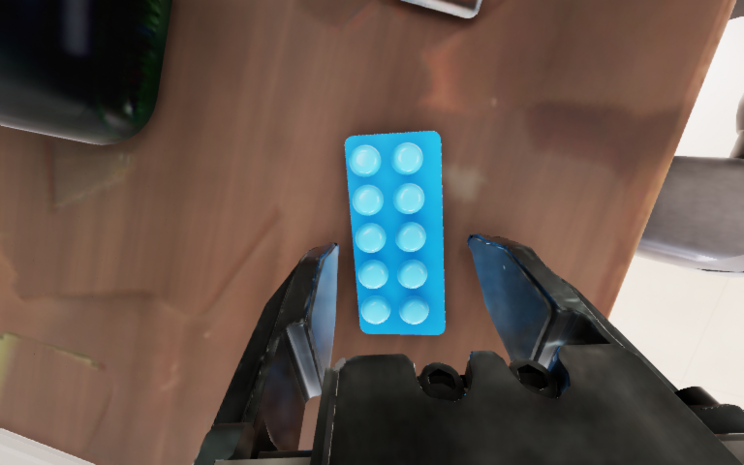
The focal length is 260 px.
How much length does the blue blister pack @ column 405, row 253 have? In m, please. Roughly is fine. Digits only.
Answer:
0.09
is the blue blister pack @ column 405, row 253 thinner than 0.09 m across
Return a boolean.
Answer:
true
